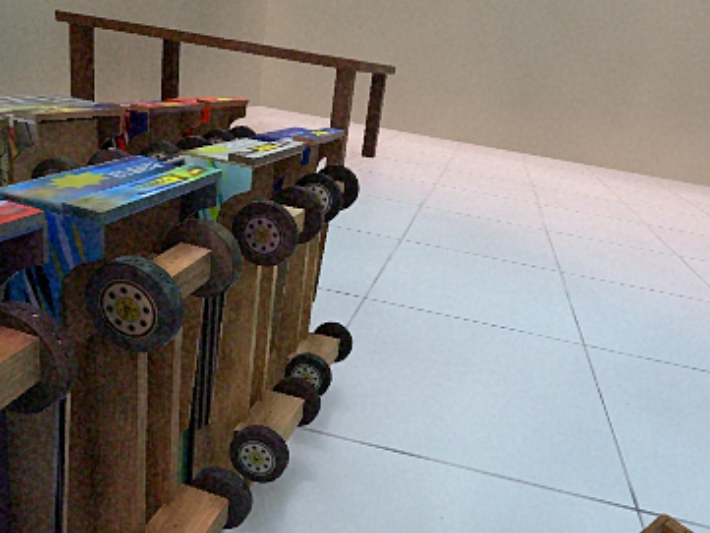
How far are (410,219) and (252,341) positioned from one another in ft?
3.85

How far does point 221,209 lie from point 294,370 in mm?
243

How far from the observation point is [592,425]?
29.03 inches

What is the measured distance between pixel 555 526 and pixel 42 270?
52.4 centimetres

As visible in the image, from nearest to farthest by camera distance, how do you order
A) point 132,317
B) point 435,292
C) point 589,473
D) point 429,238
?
1. point 132,317
2. point 589,473
3. point 435,292
4. point 429,238

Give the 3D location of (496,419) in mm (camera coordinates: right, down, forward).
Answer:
(187, 201, 726)

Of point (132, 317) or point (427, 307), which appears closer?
point (132, 317)

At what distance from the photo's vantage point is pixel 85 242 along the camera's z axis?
0.887ft

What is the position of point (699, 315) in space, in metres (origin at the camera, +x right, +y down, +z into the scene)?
(0.764, 0.110, 1.175)

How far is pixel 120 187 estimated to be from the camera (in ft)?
0.96

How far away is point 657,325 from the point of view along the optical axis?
1.09 metres

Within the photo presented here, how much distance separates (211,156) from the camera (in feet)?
1.34

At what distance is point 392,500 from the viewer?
22.71 inches

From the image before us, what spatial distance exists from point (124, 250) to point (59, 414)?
89 millimetres

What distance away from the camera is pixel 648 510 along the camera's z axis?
59.8 cm

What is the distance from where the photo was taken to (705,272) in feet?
4.93

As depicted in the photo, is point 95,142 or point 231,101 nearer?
point 95,142

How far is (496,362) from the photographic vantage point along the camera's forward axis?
2.852ft

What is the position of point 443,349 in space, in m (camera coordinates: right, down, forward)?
(0.144, 0.132, 0.892)

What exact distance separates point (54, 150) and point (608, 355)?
86.7 cm

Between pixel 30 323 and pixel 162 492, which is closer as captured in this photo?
pixel 30 323

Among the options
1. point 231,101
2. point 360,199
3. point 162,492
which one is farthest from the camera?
point 360,199

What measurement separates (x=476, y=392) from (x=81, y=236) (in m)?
0.62
